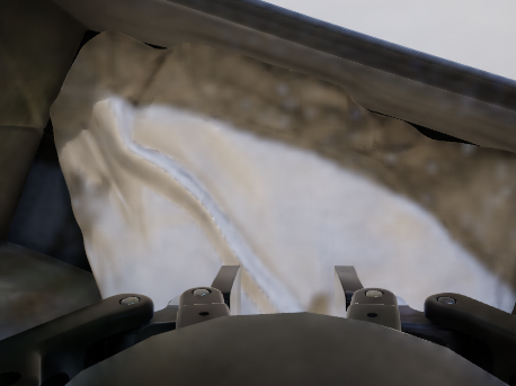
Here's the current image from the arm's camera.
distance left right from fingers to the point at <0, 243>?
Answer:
6.2 inches left.
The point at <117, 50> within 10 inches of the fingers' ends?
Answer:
Yep.
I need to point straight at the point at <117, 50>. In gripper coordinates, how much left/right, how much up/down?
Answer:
3.1 inches left; 3.9 inches up.
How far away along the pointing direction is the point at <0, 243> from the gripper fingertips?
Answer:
3.2 inches.
